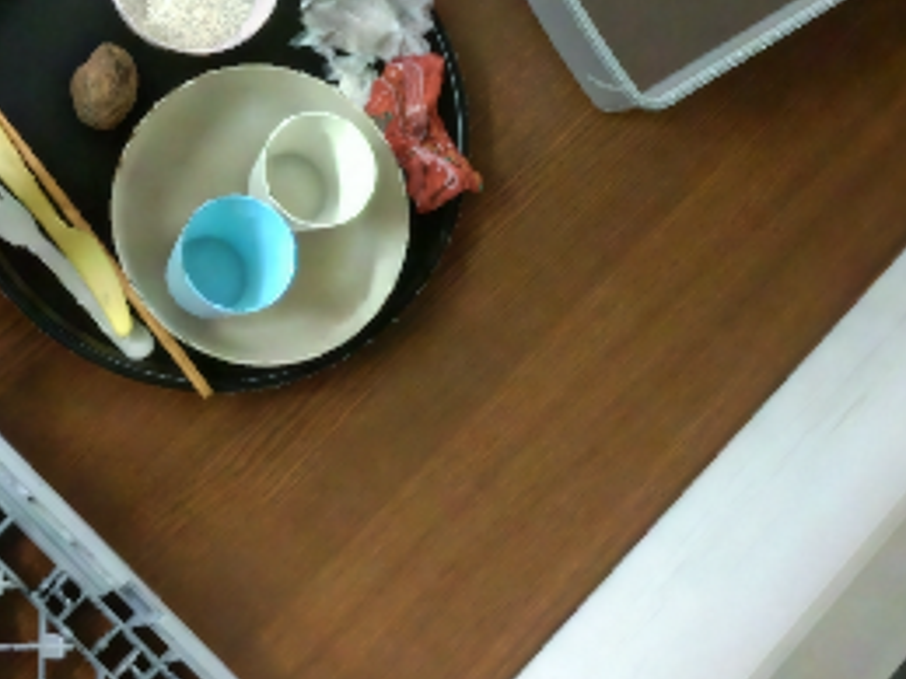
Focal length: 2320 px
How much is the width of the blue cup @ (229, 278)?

0.08 m

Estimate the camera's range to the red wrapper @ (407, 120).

1.61 m

